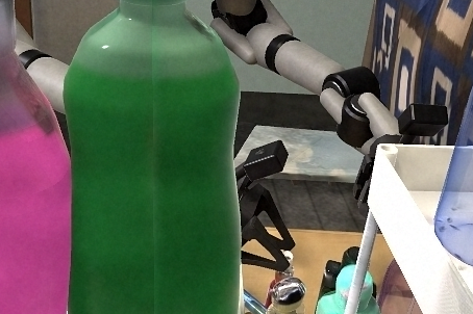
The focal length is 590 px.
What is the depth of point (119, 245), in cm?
25.6
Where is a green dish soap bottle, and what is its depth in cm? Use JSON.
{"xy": [178, 267], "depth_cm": 26.4}
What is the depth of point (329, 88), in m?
0.793
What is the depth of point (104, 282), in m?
0.264
